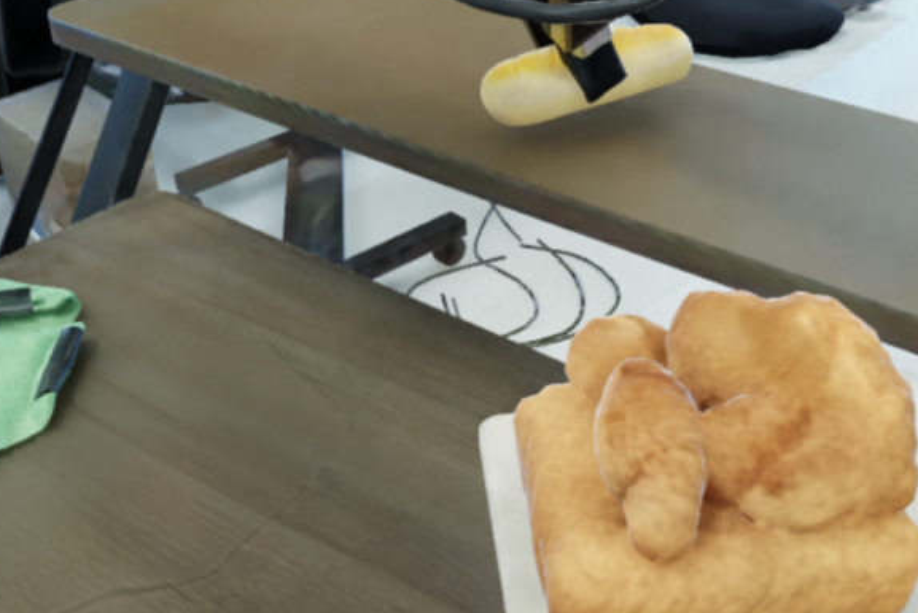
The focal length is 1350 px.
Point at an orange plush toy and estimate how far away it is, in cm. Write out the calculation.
Pixel: (772, 515)
Edges: (523, 491), (917, 441)
Span in the image = sqrt((917 - 523)^2 + (491 - 441)^2) = 397 px
Real span: about 10.6 cm
Distance = focal length * real span / span in the image = 1350 * 10.6 / 397 = 36.0 cm
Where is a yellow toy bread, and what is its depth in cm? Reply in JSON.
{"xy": [519, 99], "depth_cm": 56.0}
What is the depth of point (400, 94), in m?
0.626
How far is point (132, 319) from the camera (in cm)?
69.8
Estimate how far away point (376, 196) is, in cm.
227.9
